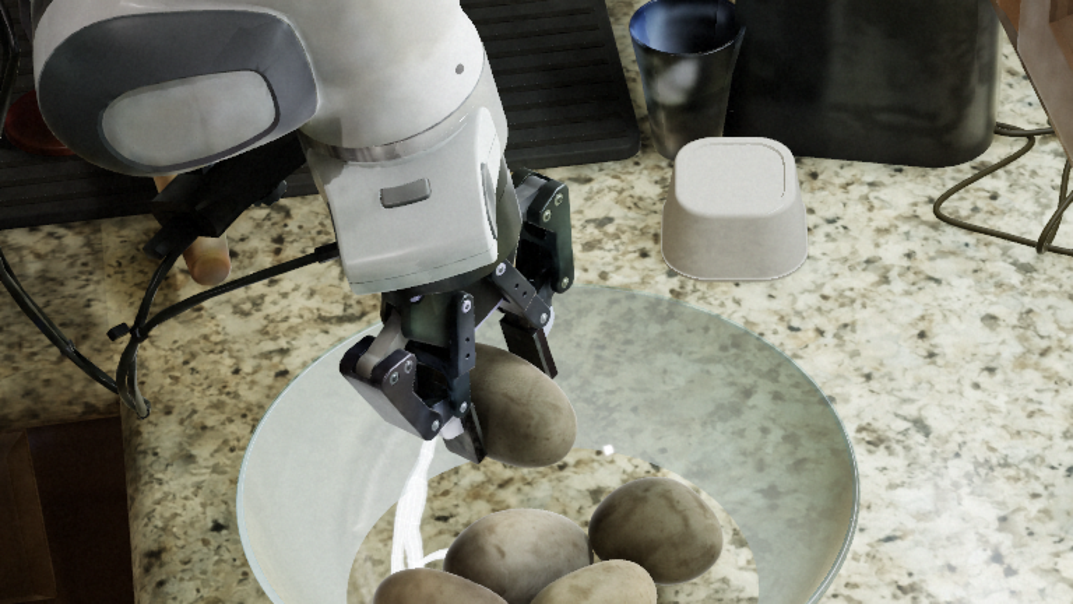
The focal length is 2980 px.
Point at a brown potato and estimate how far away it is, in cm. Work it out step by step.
Position in the image: (546, 434)
Edge pixels: (523, 359), (523, 468)
Apparent span = 468 - 359 = 109 px
Real span ~ 5.2 cm
Depth = focal length * real span / apparent span = 2980 * 5.2 / 109 = 142.2 cm
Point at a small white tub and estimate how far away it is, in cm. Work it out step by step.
Position in the image: (746, 203)
Edge pixels: (662, 209), (806, 209)
Apparent span = 806 - 662 = 144 px
Real span ~ 8.2 cm
Depth = focal length * real span / apparent span = 2980 * 8.2 / 144 = 169.7 cm
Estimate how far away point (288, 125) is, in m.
1.22
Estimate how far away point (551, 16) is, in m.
1.87
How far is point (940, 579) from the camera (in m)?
1.50
